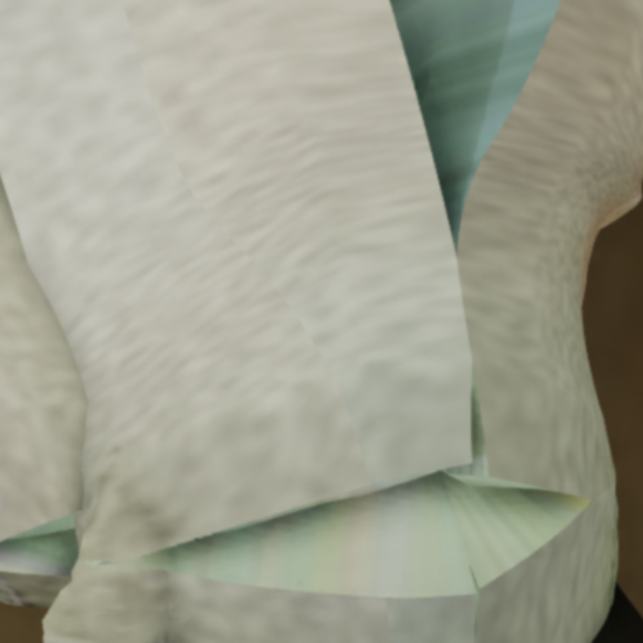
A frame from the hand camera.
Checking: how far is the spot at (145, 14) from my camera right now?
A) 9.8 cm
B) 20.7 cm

A

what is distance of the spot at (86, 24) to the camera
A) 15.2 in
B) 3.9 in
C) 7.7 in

B

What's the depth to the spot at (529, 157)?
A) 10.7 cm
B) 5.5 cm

A

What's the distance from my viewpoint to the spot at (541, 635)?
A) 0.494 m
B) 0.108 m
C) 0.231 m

B

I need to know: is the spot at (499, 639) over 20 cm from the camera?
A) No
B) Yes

A

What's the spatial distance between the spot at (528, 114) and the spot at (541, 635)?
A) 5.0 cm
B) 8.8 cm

A

